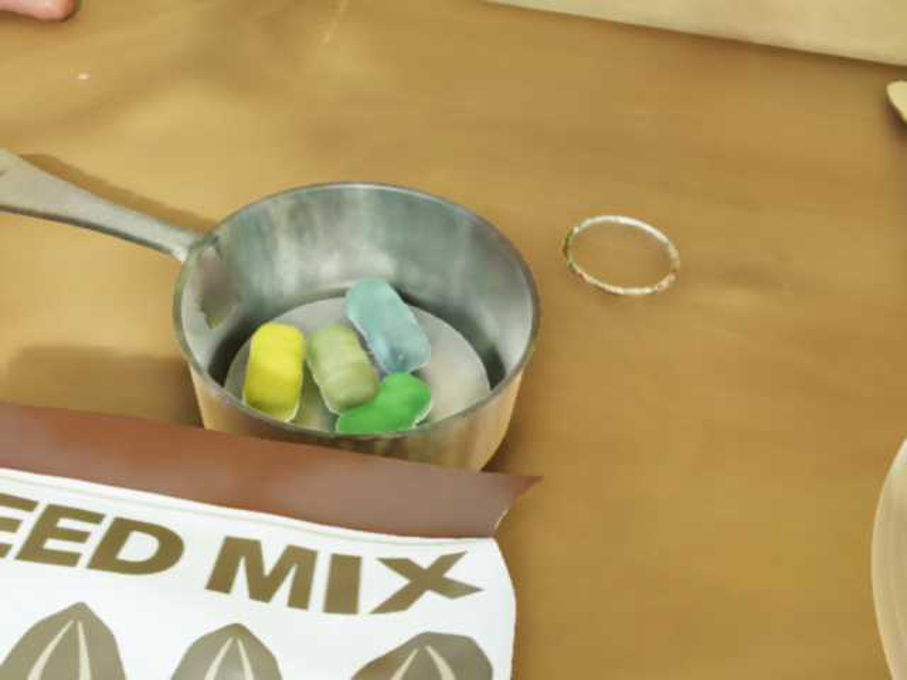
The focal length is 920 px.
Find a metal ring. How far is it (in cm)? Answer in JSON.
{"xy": [581, 278], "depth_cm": 21.6}
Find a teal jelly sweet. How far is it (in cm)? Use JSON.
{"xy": [411, 352], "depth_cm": 18.3}
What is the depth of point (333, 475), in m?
0.132
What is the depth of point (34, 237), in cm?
21.3
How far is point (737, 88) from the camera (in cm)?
28.5
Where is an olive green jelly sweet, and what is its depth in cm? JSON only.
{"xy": [355, 380], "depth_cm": 17.4}
